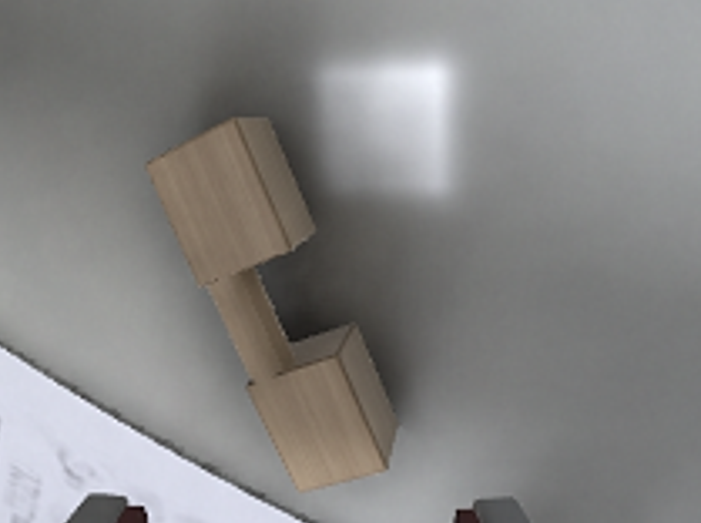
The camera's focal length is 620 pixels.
Pixel (501,310) — depth?
Answer: 4.8 inches
Please compute the straight-line distance between pixel (216,165) and pixel (256,346).
Answer: 1.3 inches
Roughly how far is pixel (501,310) from pixel (642,373) in the actual scene?
Answer: 1.3 inches
How far off is pixel (514,48) from whoever took this picture?
Answer: 4.3 inches
